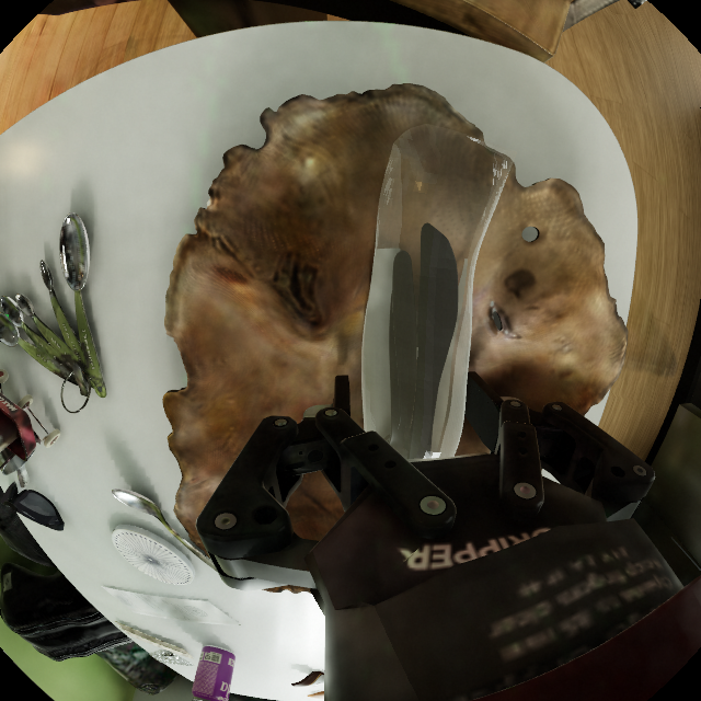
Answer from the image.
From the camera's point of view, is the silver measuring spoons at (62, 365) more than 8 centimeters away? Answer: Yes.
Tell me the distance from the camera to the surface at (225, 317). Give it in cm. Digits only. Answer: 13.6
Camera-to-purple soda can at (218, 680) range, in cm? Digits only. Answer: 29.0
